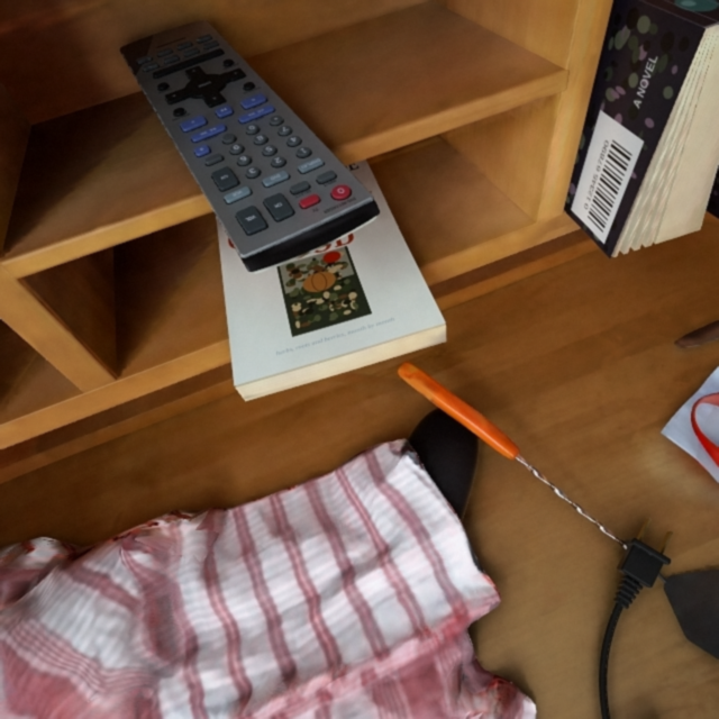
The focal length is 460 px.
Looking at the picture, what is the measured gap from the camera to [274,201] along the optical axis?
0.521ft

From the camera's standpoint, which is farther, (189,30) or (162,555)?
(162,555)

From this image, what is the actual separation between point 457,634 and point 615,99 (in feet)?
0.975

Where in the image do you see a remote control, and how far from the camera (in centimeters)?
(230, 123), 19.2 centimeters

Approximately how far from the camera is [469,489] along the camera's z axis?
32.7 centimetres

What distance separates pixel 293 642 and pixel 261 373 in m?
0.188

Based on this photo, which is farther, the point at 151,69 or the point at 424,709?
the point at 424,709

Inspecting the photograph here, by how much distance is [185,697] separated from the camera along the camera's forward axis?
11.10 inches

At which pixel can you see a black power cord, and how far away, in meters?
(640, 556), 0.277 meters

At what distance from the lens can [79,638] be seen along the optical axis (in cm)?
27.2

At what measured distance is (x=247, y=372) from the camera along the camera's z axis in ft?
0.720

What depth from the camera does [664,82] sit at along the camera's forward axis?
185 millimetres

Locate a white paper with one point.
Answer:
(690,444)

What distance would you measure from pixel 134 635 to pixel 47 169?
0.879 feet

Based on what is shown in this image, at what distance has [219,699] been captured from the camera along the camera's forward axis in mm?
278

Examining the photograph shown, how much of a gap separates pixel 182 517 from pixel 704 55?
1.272ft

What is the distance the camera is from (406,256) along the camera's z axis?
248 mm

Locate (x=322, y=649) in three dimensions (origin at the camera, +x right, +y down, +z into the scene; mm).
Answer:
(-23, 181, 287)

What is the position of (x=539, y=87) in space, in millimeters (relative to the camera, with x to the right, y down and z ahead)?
(82, -123, 208)

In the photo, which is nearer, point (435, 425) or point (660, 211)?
point (660, 211)
